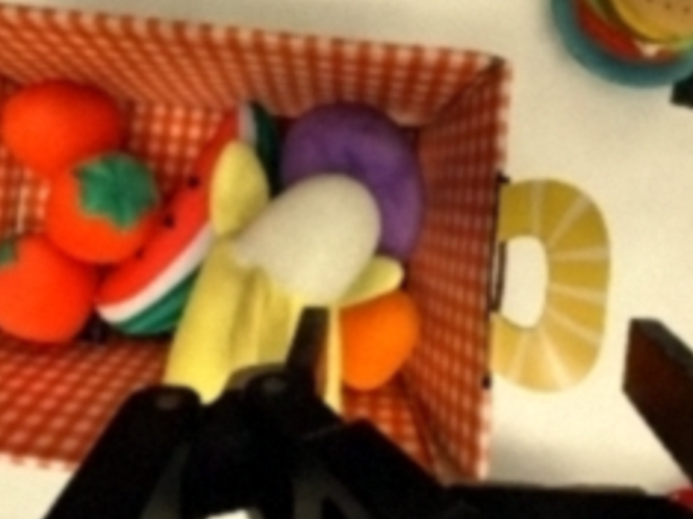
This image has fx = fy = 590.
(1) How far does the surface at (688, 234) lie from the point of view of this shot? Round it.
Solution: roughly 33 centimeters
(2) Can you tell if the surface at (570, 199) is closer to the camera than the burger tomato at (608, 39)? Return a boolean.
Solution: true
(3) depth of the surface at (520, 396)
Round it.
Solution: roughly 34 centimeters
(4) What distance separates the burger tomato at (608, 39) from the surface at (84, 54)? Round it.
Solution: roughly 26 centimeters
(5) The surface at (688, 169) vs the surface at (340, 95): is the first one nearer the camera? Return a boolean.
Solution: false
